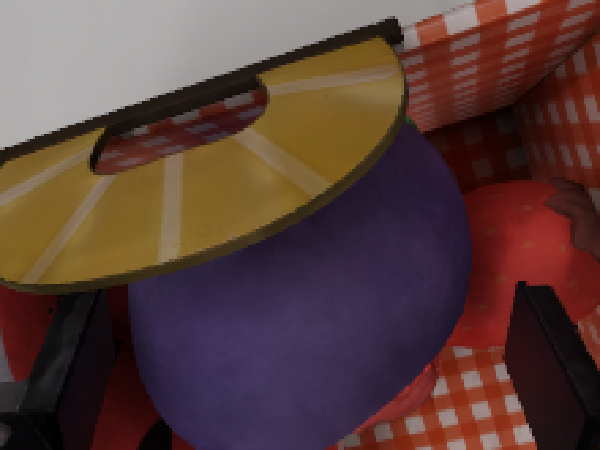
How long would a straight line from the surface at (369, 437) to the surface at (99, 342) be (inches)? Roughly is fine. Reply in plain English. Approximately 5 inches.
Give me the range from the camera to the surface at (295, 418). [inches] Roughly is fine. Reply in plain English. Depth: 5 inches.
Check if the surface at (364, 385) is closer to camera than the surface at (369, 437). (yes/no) yes
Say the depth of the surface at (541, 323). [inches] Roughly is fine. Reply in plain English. Around 6 inches.
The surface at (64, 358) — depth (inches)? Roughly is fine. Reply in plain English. Approximately 5 inches.
